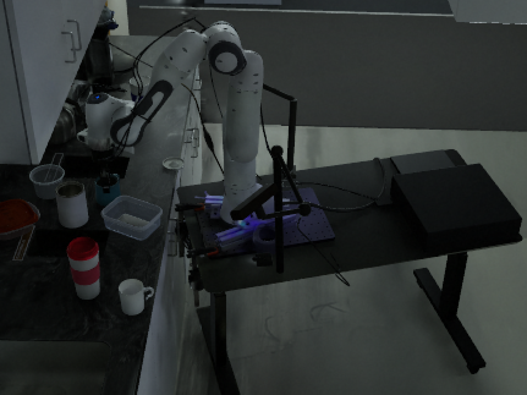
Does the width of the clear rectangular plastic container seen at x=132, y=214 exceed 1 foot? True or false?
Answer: False
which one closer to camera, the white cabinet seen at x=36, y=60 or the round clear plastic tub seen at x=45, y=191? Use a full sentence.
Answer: Looking at the white cabinet seen at x=36, y=60 and the round clear plastic tub seen at x=45, y=191, the camera sits closer to the white cabinet.
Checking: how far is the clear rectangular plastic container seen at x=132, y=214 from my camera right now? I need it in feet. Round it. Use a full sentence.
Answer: Relative to the camera, the clear rectangular plastic container seen at x=132, y=214 sits at a depth of 10 feet.
